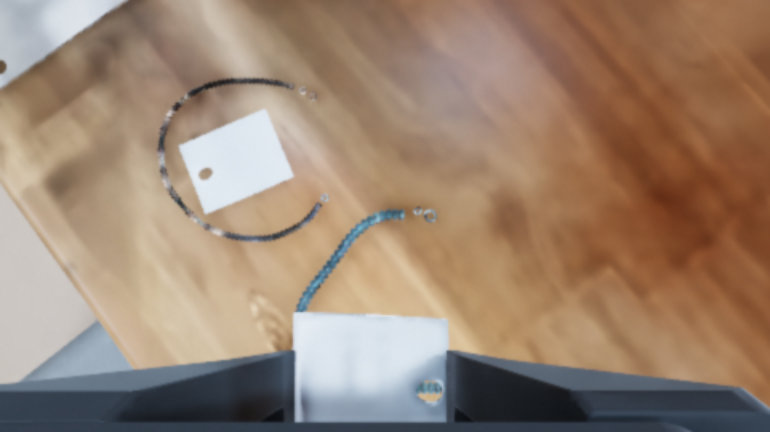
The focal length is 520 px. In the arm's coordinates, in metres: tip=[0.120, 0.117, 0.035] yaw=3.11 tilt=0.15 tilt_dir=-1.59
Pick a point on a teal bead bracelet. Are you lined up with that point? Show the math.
Teal bead bracelet: at (344, 247)
Going straight down, the gripper lands at: (376, 304)
Gap right in the picture ≈ -0.012 m
Gap up in the picture ≈ 0.022 m
Picture right, in the arm's axes = (cos(yaw), sin(yaw)) = (cos(3.11), sin(3.11)) = (-1.000, 0.032)
Picture up, in the arm's axes = (-sin(yaw), cos(yaw)) = (-0.032, -1.000)
Move = gap right · picture right + gap up · picture up = -0.012 · (-1.000, 0.032) + 0.022 · (-0.032, -1.000) = (0.011, -0.022) m
Goal = tip + move = (0.120, 0.117) + (0.011, -0.022) = (0.131, 0.095) m
Distance to move = √(0.011² + (-0.022)²) = 0.025 m
Lined up (within 0.02 m)? 0.025 ≥ 0.02, so no
